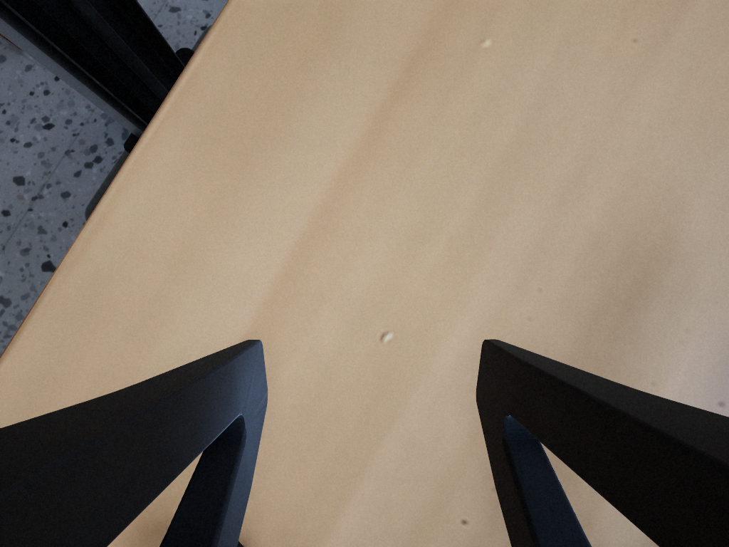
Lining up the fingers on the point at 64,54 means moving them 271 mm to the left and 95 mm up.
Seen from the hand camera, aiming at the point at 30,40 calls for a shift up.
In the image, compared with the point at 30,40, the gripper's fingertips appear lower.
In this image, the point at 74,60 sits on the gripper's left.
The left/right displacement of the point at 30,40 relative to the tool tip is 284 mm to the left.
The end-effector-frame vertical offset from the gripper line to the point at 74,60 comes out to 91 mm up.
